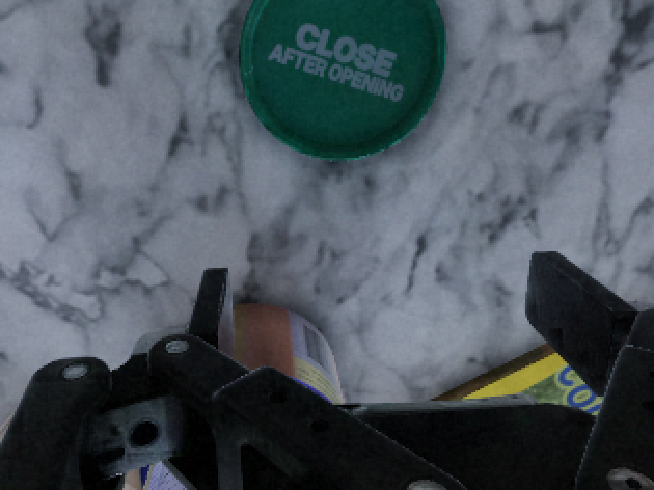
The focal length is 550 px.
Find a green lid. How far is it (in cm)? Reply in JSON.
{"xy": [304, 86], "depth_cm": 23.0}
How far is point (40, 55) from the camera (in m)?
0.23
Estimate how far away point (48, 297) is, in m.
0.26
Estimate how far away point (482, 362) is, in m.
0.28
